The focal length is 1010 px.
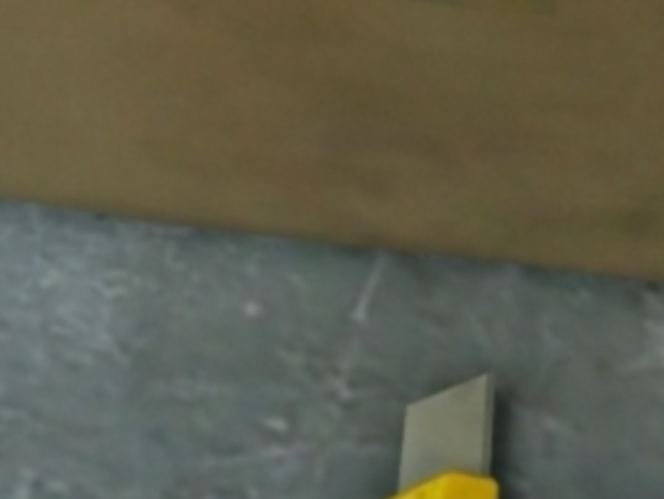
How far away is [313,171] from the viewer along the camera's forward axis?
0.654 feet

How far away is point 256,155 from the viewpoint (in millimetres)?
197

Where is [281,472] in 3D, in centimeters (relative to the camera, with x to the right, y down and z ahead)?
(-0.9, 4.5, 21.1)

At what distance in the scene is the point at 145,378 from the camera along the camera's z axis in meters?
0.223

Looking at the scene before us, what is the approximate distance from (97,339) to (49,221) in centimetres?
3.1

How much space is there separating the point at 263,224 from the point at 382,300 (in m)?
0.030

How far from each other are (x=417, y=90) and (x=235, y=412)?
84mm

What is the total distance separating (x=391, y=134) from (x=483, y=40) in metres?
0.037

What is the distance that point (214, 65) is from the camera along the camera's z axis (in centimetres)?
17.2

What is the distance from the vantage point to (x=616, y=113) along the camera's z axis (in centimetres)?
16.1

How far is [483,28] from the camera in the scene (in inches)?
5.77

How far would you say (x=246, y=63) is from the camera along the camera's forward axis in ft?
0.557

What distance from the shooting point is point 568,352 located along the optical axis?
212mm

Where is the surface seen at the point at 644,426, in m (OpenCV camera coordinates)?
(0.065, 0.037, 0.204)

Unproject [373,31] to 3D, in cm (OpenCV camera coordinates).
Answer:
(0.6, -3.3, 15.4)

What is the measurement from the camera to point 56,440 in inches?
8.66

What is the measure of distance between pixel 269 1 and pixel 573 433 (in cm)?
10.9
